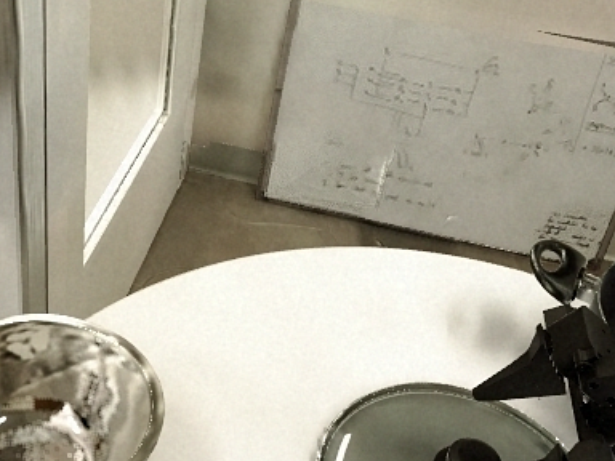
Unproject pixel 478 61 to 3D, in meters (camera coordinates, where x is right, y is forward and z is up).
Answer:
(0.401, 2.080, 0.398)

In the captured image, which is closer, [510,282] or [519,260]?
[510,282]

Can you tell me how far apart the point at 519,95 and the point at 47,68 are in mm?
1315

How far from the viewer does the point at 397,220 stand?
229.7cm

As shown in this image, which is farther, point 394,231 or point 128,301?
point 394,231

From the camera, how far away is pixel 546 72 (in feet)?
6.81

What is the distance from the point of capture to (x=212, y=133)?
7.547ft

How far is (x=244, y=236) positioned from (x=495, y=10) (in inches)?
31.45

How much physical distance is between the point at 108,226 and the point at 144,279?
403 millimetres

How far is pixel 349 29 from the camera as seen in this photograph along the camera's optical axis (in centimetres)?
207.7

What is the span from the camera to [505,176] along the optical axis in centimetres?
220.8

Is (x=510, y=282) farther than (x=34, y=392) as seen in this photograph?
Yes

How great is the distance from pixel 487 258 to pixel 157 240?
0.84 m

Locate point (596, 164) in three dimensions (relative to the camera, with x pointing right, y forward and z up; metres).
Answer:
(0.703, 2.165, 0.162)

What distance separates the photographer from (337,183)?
7.438ft

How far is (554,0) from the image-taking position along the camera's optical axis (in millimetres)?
1982

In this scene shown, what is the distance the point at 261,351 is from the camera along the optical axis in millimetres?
856
